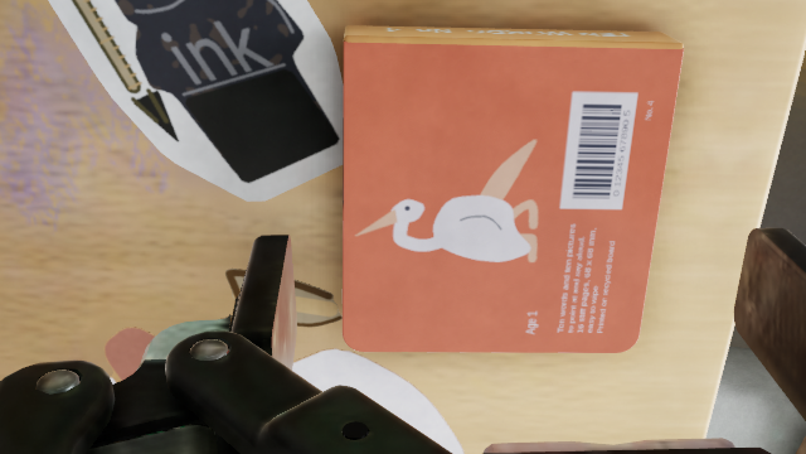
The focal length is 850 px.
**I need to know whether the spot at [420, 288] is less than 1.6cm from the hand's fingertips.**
nope

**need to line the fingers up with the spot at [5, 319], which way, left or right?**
left

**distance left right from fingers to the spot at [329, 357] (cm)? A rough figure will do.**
4 to the left

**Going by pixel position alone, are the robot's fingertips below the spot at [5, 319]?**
nope

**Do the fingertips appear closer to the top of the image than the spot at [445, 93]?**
nope

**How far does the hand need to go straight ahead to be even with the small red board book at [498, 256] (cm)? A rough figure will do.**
1

